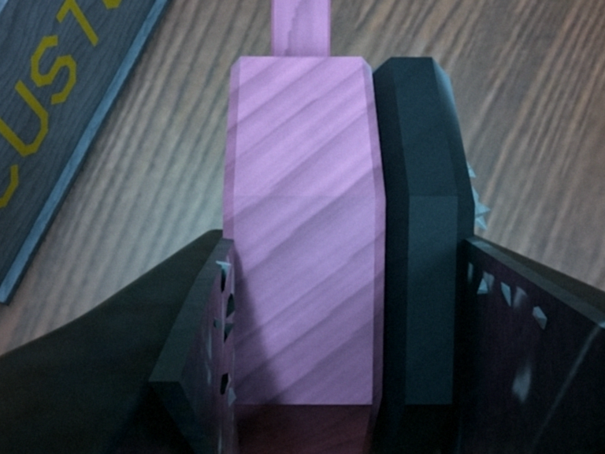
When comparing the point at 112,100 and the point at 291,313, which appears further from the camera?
the point at 112,100

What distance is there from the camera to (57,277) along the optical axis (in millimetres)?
328

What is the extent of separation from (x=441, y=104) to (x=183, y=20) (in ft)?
1.063

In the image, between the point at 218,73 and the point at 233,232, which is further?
the point at 218,73

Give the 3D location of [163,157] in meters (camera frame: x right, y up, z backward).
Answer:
(-0.063, 0.031, -0.346)

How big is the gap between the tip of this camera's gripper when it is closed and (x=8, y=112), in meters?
0.250

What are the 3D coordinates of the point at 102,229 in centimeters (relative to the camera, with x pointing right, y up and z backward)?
(-8.7, -0.1, -33.5)

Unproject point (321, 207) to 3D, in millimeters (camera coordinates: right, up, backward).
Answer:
(2, 2, -65)

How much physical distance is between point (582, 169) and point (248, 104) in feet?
0.920

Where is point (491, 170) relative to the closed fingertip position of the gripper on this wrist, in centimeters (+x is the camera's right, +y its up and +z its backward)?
(7.6, 3.0, -24.5)

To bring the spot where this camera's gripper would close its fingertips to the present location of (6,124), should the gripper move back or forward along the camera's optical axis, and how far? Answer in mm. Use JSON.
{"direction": "forward", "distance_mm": 215}

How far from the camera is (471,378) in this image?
2.55 inches

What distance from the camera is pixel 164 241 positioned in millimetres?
330

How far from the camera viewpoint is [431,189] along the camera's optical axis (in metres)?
0.066

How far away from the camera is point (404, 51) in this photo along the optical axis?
35.6 centimetres

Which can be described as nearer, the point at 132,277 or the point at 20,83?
the point at 20,83

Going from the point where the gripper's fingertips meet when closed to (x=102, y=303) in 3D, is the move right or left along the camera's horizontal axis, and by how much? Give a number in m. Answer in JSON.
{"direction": "left", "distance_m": 0.017}

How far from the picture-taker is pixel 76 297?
0.323 meters

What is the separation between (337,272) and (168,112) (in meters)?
0.302

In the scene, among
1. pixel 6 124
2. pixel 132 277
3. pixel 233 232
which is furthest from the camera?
pixel 132 277

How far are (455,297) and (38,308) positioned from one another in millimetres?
286

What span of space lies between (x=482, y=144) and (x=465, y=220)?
27.6 centimetres

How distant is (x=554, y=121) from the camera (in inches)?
13.17

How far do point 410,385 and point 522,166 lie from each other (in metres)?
0.276

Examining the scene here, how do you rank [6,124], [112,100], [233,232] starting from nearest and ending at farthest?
[233,232]
[6,124]
[112,100]

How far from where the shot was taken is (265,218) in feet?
0.215

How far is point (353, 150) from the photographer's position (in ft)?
0.225
